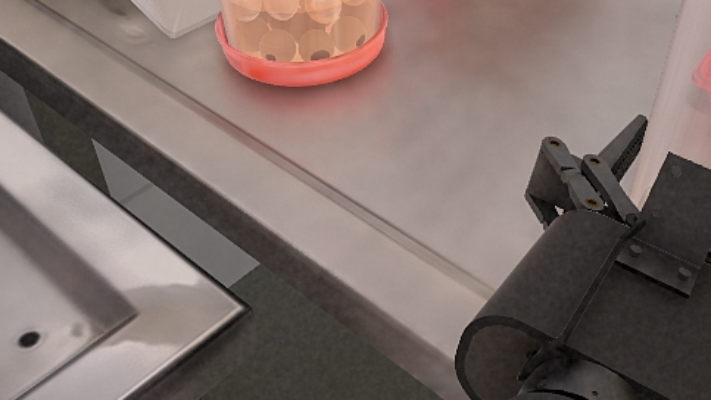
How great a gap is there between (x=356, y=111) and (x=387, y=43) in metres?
0.089

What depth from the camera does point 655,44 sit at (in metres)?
0.631

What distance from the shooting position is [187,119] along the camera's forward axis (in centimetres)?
56.9

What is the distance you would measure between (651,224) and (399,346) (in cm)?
18.9

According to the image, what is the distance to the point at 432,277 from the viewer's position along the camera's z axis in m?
0.456

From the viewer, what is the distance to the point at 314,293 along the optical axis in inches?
19.38

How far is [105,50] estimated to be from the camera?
643mm

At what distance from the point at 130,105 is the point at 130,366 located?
204 mm

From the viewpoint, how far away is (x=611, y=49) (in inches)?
24.78

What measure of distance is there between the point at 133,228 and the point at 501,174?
0.768 feet

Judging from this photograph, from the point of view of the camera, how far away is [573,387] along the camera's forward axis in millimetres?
242

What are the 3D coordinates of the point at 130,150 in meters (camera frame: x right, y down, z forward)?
(-0.153, -0.035, 0.581)

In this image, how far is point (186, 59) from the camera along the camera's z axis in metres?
0.646

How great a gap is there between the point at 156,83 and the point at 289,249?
20.1 cm

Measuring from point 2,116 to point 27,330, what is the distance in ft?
0.631

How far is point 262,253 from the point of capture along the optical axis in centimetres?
51.5

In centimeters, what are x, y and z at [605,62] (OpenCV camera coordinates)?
(19.1, -10.5, 61.7)

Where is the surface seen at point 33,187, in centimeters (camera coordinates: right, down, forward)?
(-20.9, -0.9, 56.1)
